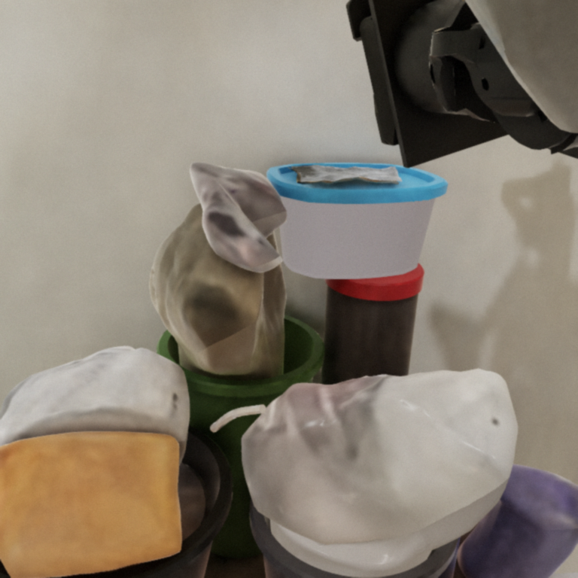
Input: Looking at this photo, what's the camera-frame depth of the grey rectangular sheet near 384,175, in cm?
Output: 60.1 cm
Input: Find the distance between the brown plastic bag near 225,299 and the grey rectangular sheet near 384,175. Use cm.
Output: 21.6 cm
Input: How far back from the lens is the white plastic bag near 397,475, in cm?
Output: 43.7 cm
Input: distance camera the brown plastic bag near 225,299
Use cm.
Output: 47.0 cm
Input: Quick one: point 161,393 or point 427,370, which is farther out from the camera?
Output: Point 427,370
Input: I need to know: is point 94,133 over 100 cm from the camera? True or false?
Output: False
